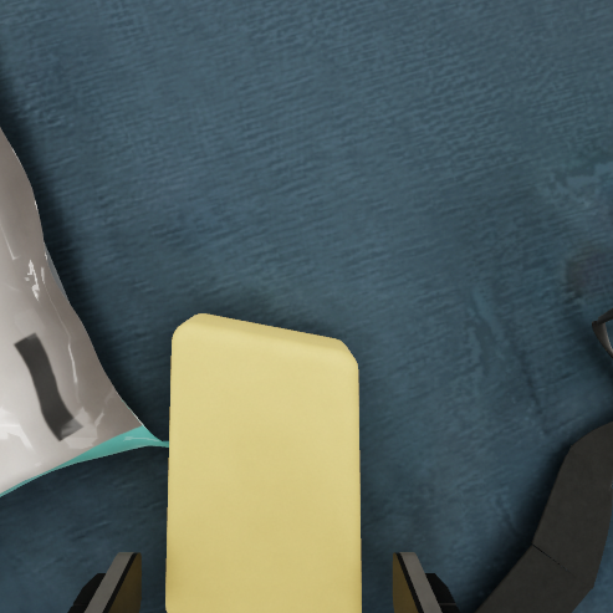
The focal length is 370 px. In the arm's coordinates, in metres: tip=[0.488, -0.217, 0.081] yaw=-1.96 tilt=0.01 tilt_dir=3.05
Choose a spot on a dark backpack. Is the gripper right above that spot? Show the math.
Dark backpack: pixel (568, 516)
Spot straight below the gripper: (269, 517)
Offset right in the image ≈ 0.116 m
Offset up in the image ≈ 0.008 m
Image right, in the arm's axes = (cos(yaw), sin(yaw)) = (cos(-1.96), sin(-1.96)) = (-0.379, -0.925)
Image up, in the arm's axes = (-sin(yaw), cos(yaw)) = (0.925, -0.379)
Move = offset right * image right + offset up * image up = 0.116 * (-0.379, -0.925) + 0.008 * (0.925, -0.379) = (-0.037, -0.110) m
Goal = tip + move = (0.488, -0.217) + (-0.037, -0.110) = (0.451, -0.327) m
Distance to move = sqrt((-0.037)^2 + (-0.110)^2) = 0.116 m
Lined up (within 0.02 m)? 0.116 >= 0.02, so no
